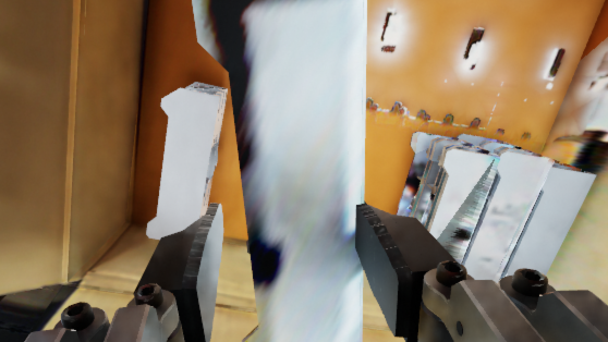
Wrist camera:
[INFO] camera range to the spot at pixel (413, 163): 40 centimetres.
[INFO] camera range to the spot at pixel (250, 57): 10 centimetres.
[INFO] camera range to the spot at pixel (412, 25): 36 centimetres.
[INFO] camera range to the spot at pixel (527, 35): 38 centimetres.
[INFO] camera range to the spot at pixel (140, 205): 38 centimetres.
